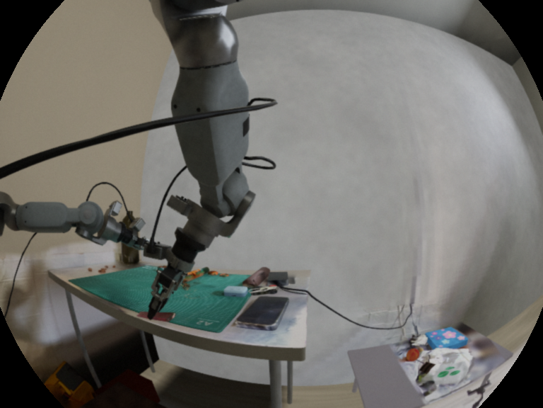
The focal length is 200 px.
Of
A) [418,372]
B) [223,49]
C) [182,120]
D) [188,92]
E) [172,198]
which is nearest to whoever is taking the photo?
[182,120]

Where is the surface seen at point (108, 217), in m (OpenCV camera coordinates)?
(-0.472, 0.038, 0.445)

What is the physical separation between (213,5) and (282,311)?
0.491 m

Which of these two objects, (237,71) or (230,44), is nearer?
(230,44)

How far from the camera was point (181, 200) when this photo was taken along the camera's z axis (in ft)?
1.174

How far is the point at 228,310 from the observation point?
397 mm

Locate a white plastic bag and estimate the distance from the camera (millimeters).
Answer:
[428, 367], 422 millimeters

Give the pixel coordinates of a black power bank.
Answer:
(276, 279)

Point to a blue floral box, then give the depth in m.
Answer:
(452, 338), 0.552 m

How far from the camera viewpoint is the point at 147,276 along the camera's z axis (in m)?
0.629

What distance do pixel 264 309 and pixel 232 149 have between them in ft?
1.067

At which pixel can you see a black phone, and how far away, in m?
[272, 309], 0.383 m

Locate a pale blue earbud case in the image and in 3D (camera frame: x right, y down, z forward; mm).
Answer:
[237,290], at (-89, 230, 492)

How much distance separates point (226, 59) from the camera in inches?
6.77

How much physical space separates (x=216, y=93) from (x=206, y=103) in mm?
17

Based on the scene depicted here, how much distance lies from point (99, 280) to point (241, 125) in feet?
2.306

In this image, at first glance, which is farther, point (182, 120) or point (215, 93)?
point (215, 93)

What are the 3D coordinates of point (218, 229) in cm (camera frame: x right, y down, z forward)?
(-9.7, 4.7, 35.4)

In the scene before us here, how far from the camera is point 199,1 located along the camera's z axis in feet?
0.355

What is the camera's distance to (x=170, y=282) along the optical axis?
0.299m

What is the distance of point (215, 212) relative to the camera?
1.170ft

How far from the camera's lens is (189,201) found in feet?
1.177
